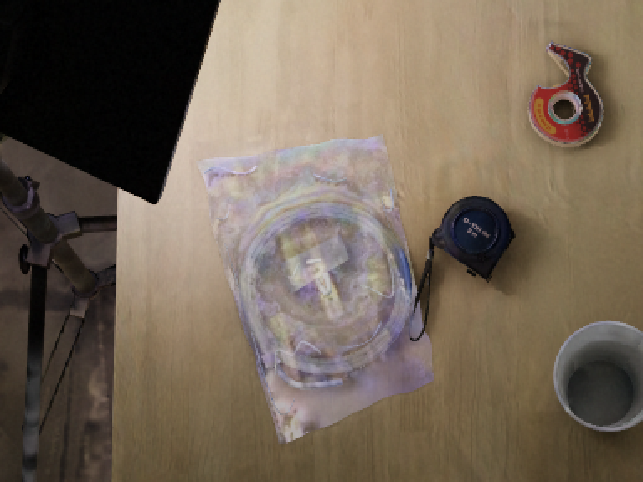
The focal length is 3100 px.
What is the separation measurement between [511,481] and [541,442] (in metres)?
0.042

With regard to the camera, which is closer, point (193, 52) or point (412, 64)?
point (193, 52)

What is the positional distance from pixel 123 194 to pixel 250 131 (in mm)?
124

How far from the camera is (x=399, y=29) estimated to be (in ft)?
8.936

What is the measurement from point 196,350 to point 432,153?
10.55 inches

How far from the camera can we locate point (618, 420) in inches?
104.61

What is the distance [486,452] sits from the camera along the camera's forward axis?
2.663 metres

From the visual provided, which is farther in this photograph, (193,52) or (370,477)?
(370,477)

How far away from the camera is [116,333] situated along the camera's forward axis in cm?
269.0

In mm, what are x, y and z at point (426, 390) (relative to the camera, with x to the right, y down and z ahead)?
(90, 129, 2673)

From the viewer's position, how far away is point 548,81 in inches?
106.77

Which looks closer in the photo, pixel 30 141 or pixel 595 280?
pixel 30 141

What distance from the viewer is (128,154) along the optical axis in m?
2.372

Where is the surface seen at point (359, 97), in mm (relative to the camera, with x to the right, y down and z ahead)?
(33, -125, 2715)

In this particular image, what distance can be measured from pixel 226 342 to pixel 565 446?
0.999ft

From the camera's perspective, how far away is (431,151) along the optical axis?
8.877 feet

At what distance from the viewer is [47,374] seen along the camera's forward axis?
3.371 meters
